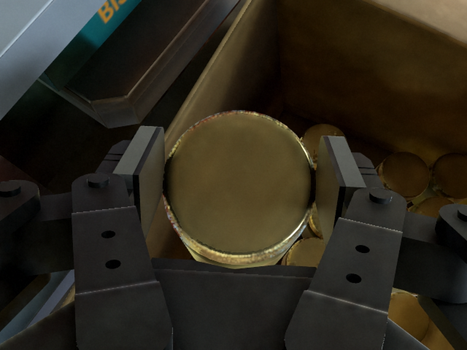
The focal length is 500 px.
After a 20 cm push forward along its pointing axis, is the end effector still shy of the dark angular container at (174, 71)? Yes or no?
Yes.

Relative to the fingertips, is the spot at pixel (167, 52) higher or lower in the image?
Higher.

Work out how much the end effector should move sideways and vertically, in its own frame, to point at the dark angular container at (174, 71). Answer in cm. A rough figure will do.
Left 6 cm and down 4 cm.

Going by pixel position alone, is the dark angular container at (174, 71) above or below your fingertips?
Above.

